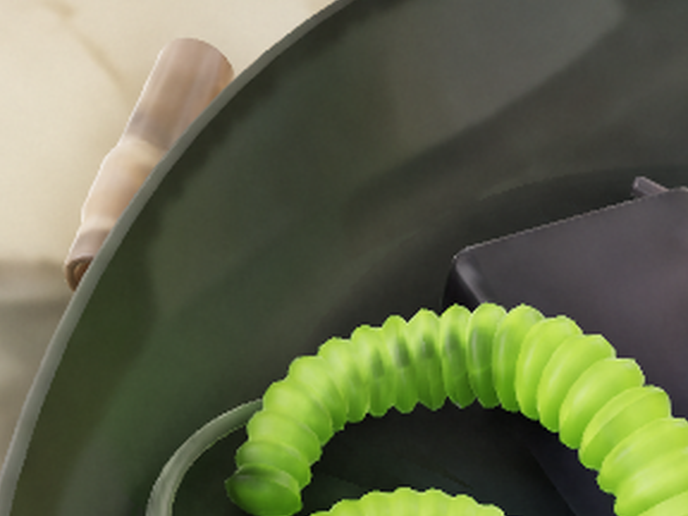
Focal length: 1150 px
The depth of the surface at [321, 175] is 182 millimetres.
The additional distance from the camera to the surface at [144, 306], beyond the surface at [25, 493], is 25 millimetres.
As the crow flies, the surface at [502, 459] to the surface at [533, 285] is 25 millimetres.
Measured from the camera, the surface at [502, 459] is 167 millimetres away.
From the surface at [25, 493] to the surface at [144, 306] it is 34 millimetres.
